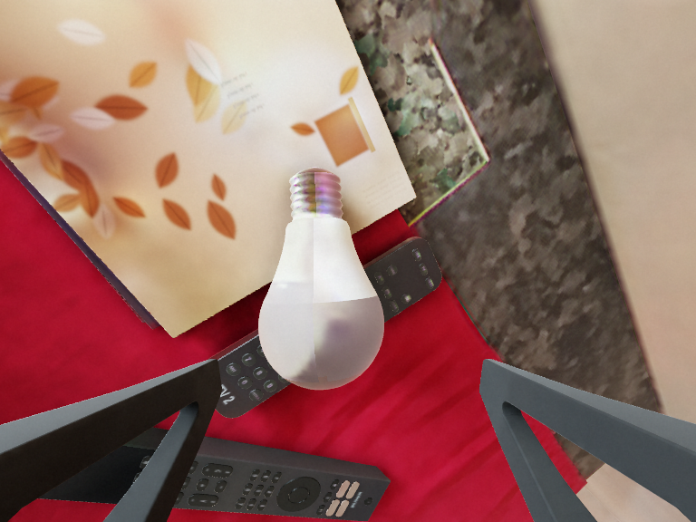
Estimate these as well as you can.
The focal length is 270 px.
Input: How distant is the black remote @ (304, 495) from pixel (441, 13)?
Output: 33.0 cm
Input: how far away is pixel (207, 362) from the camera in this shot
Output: 9.2 cm
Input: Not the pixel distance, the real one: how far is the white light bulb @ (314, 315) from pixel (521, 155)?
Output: 18.8 cm
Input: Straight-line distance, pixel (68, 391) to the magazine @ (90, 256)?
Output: 8.6 cm
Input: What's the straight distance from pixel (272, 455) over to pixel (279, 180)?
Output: 18.8 cm
